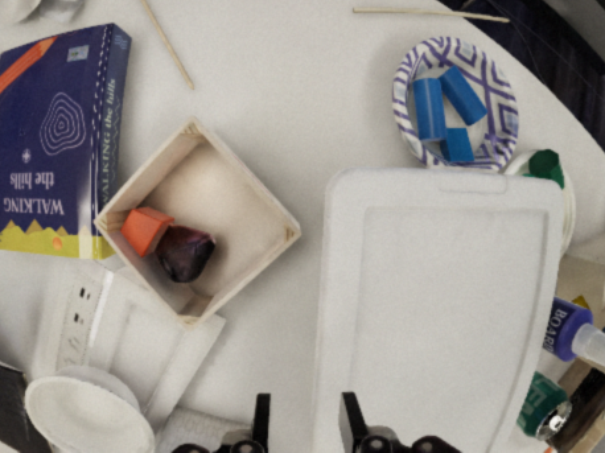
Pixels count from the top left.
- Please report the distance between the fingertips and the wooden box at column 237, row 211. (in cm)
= 20.0
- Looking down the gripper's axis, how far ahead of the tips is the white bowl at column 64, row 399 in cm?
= 13.8
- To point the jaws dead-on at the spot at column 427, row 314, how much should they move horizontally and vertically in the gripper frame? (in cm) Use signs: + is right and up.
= (8.8, 2.1)
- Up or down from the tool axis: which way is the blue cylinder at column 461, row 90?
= up
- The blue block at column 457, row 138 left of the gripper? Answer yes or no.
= No.
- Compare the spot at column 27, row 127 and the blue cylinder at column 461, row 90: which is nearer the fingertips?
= blue cylinder at column 461, row 90
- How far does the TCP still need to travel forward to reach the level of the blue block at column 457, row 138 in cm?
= 15.6
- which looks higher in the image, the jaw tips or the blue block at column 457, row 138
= The blue block at column 457, row 138.
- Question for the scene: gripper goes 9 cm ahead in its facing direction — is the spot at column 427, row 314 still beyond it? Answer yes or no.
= No.
